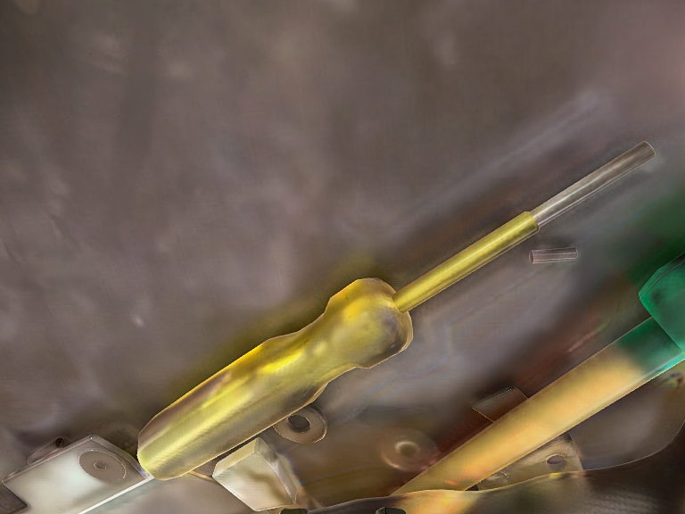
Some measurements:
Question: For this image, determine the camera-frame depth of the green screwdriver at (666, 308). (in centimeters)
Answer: 9.0 centimeters

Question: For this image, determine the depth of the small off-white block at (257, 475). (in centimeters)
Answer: 13.0 centimeters

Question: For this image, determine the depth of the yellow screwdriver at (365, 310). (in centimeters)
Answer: 9.4 centimeters

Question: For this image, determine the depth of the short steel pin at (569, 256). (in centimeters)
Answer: 10.0 centimeters

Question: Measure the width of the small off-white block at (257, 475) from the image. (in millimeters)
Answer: 15 millimeters

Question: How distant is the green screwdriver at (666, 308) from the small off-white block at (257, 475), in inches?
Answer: 3.9 inches

